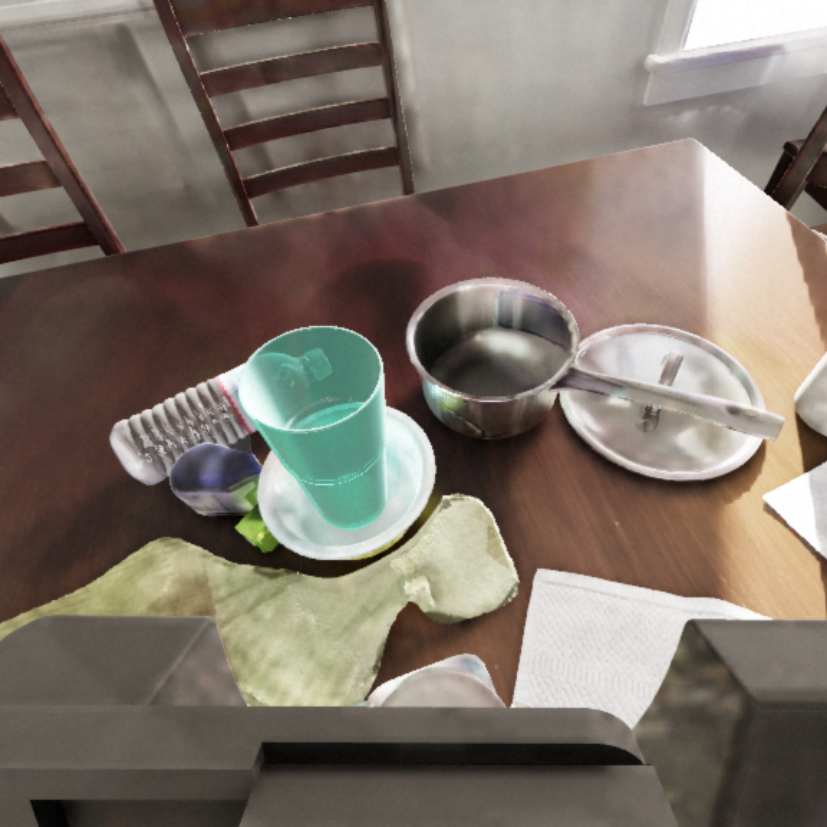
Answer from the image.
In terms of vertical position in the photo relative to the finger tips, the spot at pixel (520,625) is further up.
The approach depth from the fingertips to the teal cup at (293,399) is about 22.4 centimetres.
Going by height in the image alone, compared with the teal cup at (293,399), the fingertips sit lower.
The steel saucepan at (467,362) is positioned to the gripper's right.
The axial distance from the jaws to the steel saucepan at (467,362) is 39.4 centimetres.
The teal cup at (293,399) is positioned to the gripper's left.
